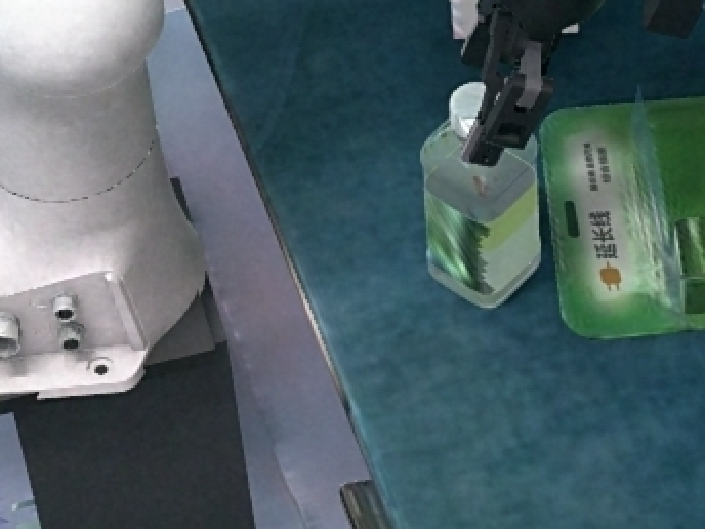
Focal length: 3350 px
Please report the distance between the lens and the clear water bottle at <499, 259>. Answer in a sentence.
=> From the lens, the clear water bottle at <499, 259> is about 2.1 meters away.
Tell me the distance between the spot at <44, 222> and the green plastic blister package at <691, 163>. Answer in a sentence.
=> The estimated distance from the green plastic blister package at <691, 163> to the spot at <44, 222> is 0.4 meters.
Tell me how far into the scene the spot at <91, 452> sits, measured from the camera. Answer in a sentence.
=> The spot at <91, 452> has a depth from the camera of 2.1 meters.
What distance separates the green plastic blister package at <691, 163> from the camera? Answer in a sentence.
=> The range from the camera to the green plastic blister package at <691, 163> is 2.1 meters.
